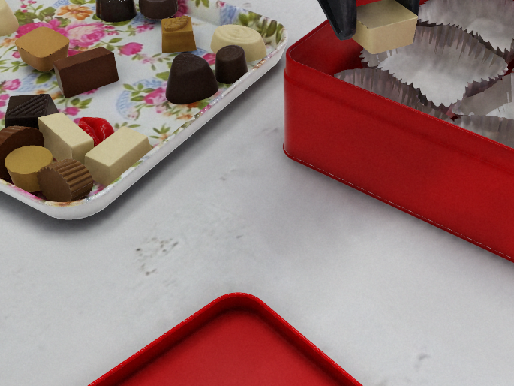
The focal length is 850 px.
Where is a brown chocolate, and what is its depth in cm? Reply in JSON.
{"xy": [58, 186], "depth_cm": 43.6}
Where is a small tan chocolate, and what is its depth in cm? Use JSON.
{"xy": [178, 31], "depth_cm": 55.0}
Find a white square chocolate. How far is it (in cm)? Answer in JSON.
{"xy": [388, 34], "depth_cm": 40.7}
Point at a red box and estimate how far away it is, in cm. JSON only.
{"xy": [389, 139], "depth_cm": 42.9}
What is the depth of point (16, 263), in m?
0.42
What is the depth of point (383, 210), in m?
0.45
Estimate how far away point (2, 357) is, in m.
0.38
